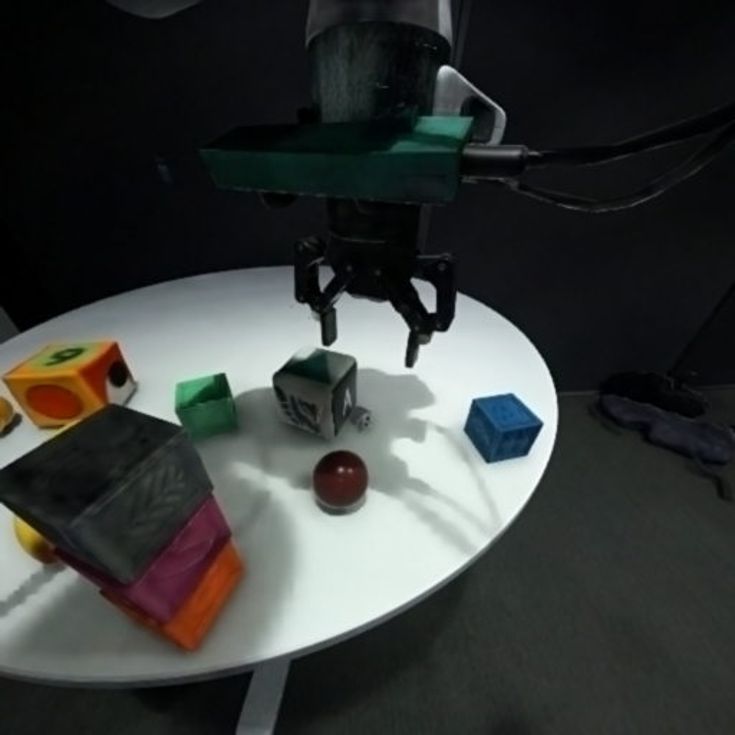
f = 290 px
Distance of the white black cube @ (320, 398) from the lens?
[a] 17.9 centimetres [b] 10.3 centimetres [c] 31.1 centimetres
Answer:
c
Tell me the distance between the camera and the green cube @ (200, 409).
[a] 260.2 centimetres [b] 32.8 centimetres [c] 65.4 centimetres [d] 130.5 centimetres
Answer:
b
How far does the pink cube @ (150, 597) lie from the point of view of this shot?
[a] 14.9 centimetres [b] 10.4 centimetres
Answer:
a
